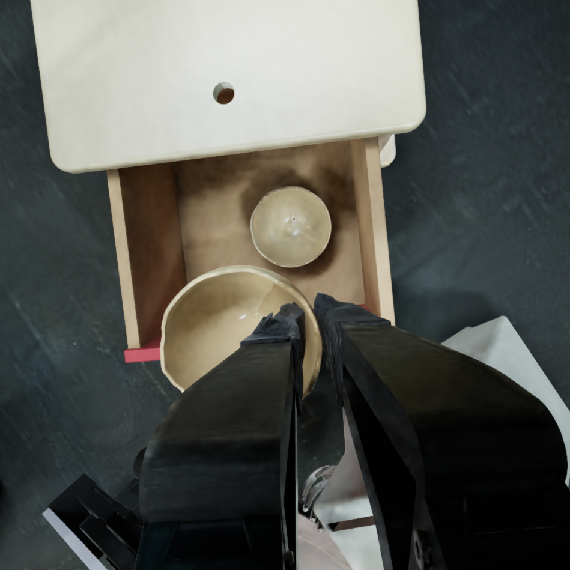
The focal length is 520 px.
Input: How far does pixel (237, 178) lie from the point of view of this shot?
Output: about 299 millimetres
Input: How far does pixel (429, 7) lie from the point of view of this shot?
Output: about 298 millimetres
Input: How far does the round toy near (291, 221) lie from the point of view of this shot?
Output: about 297 millimetres
